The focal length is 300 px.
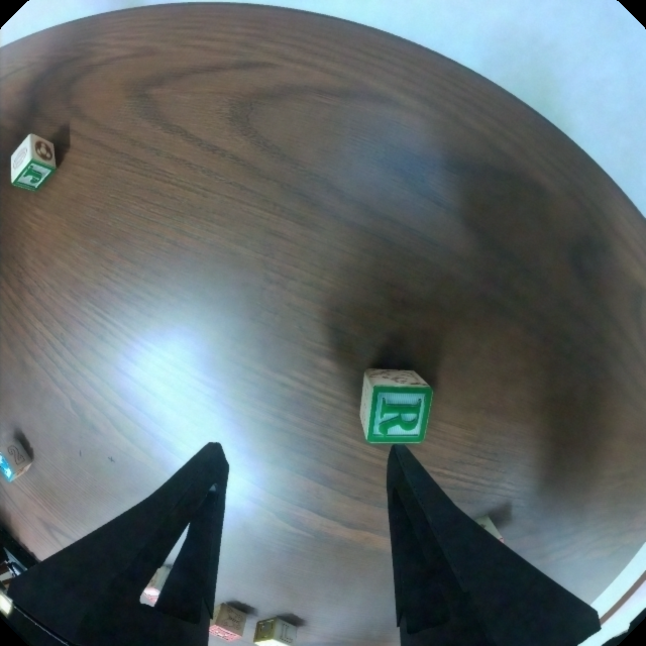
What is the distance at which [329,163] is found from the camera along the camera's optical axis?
15.1 centimetres

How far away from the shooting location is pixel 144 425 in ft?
0.56

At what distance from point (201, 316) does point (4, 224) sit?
24.1 centimetres

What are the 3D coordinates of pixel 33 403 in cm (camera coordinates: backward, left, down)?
(-17.1, 25.5, 7.1)

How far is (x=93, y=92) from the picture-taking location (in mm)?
142

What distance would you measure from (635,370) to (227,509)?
35.8cm

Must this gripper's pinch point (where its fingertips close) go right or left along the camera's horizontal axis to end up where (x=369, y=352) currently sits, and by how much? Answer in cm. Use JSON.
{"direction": "right", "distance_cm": 3.1}

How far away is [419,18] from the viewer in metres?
0.15

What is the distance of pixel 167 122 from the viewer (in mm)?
147

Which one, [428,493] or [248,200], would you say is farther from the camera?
[248,200]

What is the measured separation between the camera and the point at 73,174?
0.15 meters

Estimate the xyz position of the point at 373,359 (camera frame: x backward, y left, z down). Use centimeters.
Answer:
(-16.3, -2.8, 2.0)

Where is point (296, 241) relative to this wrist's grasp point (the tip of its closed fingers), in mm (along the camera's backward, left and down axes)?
(-61, 8, -89)

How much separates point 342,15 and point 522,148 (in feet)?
0.70

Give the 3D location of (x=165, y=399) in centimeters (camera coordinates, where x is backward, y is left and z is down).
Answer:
(-16.7, 9.9, 4.8)

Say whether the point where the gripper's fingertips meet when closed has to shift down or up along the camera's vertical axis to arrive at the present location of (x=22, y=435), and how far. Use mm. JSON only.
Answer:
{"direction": "down", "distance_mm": 66}

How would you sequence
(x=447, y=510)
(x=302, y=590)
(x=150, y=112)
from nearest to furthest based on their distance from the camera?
(x=447, y=510), (x=150, y=112), (x=302, y=590)

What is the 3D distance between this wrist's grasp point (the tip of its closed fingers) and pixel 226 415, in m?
0.09

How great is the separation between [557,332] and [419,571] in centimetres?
17.4

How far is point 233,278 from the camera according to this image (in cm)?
15.9

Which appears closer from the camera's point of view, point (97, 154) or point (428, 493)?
point (428, 493)

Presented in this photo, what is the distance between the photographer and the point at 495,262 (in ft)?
0.51

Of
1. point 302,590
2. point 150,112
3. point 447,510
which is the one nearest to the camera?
point 447,510

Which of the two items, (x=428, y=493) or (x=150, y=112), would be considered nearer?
(x=428, y=493)

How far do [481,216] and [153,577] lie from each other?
0.38m

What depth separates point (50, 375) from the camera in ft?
0.55

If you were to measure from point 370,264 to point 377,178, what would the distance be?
0.05 meters
